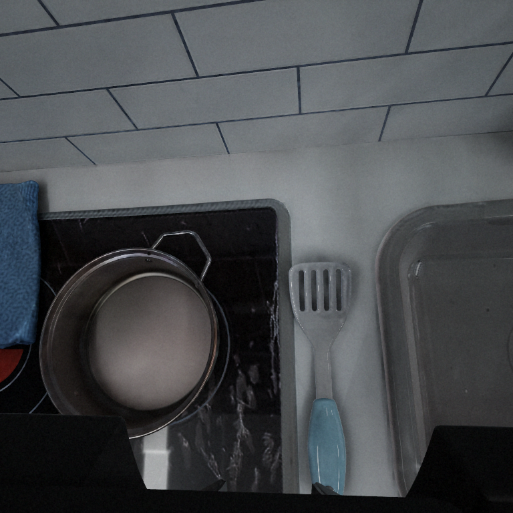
> The spatula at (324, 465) or the silver pot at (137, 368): which one is nearer the fingertips?
The spatula.
> Pixel (136, 187) is the target. How far do I shift sideways and vertically to align? Round it.
Left: 0.09m; up: 0.09m.
> Along the gripper's forward direction, how far do the fingertips have left to pixel (136, 187)? Round it.
0.15m.
